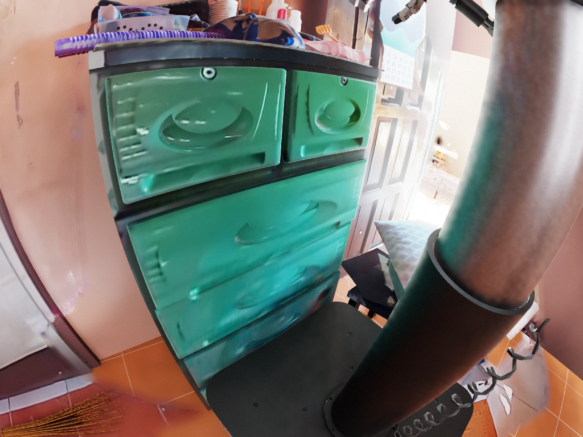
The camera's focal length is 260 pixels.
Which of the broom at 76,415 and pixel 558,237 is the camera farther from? broom at 76,415
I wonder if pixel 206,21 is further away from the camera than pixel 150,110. yes
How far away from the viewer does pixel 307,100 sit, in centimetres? 44.1
